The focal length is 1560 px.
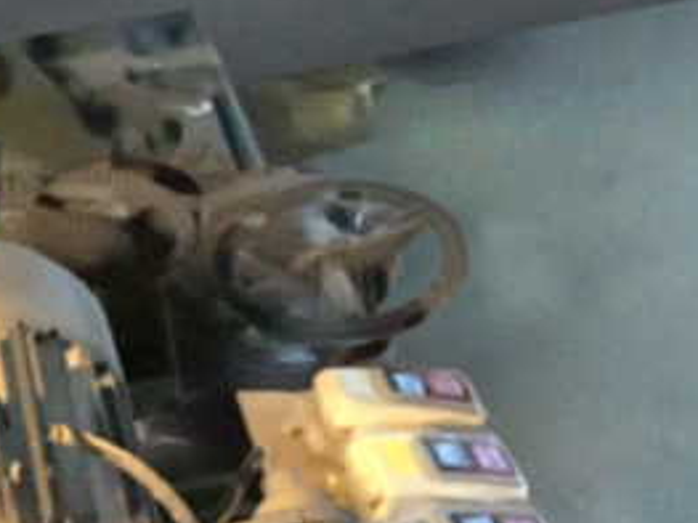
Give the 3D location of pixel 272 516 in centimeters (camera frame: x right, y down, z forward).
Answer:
(-3.6, 12.1, 74.4)

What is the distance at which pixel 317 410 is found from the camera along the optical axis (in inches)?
37.85

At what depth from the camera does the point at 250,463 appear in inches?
35.30

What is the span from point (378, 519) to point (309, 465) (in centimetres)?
7.3

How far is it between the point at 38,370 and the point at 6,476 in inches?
4.29

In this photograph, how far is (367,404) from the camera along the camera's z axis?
36.70 inches

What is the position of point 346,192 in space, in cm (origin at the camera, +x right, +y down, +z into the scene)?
(-0.2, -7.1, 159.6)

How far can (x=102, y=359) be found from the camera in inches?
36.75

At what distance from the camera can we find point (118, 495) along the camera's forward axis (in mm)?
817

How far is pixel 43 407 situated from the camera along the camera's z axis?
2.825ft

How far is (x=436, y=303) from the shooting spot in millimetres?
1447

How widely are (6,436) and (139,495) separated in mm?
76

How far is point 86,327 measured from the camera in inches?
36.79
